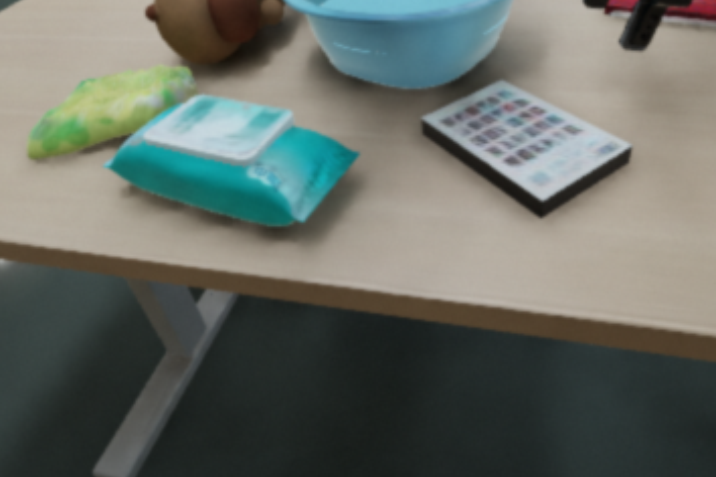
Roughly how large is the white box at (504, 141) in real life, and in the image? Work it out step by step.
Real size ≈ 14.9 cm
Opposite edges: (440, 109), (594, 185)
Size in the image = √((594 - 440)² + (185 - 109)²) = 172 px
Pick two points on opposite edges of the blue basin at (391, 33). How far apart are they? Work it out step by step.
Real size ≈ 20.5 cm
Opposite edges: (293, 8), (509, 8)
Size in the image = 509 - 293 = 216 px
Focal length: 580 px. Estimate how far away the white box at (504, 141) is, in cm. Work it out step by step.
Depth = focal length × real size / size in the image = 580 × 14.9 / 172 = 50.2 cm
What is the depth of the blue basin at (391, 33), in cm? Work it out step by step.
Depth = focal length × real size / size in the image = 580 × 20.5 / 216 = 55.0 cm
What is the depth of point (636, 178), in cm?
44.6
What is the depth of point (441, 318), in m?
0.389
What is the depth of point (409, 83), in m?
0.574
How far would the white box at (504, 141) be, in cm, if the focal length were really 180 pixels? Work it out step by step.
Depth = focal length × real size / size in the image = 180 × 14.9 / 172 = 15.6 cm
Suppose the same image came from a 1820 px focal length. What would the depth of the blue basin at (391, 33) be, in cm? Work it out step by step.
Depth = focal length × real size / size in the image = 1820 × 20.5 / 216 = 172.7 cm
